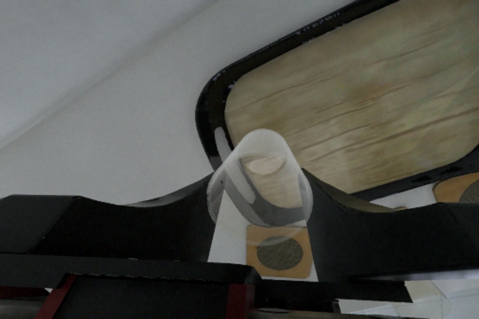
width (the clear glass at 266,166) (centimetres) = 6.8
